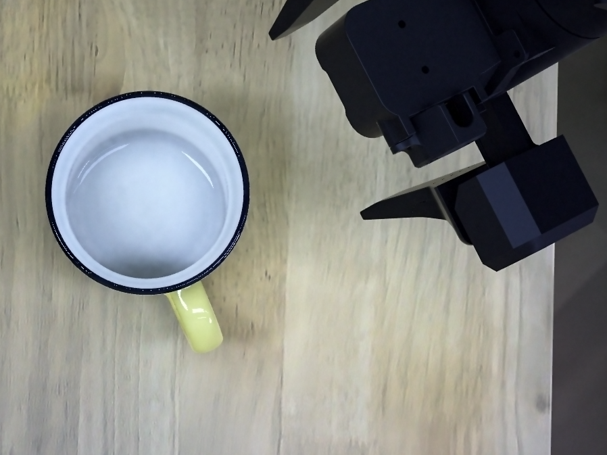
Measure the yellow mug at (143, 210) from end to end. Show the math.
True span ≈ 9.6 cm
Opposite edges: (127, 293), (167, 92)
Apparent span = √((167 - 127)² + (293 - 92)²) = 205 px
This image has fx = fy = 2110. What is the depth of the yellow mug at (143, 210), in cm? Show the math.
Distance = focal length · true span / apparent span = 2110 · 9.6 / 205 = 98.8 cm
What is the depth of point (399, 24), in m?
0.826
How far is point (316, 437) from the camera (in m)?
1.067
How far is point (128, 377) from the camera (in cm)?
106.5
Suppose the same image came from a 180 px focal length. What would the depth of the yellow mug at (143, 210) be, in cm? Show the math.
Distance = focal length · true span / apparent span = 180 · 9.6 / 205 = 8.4 cm
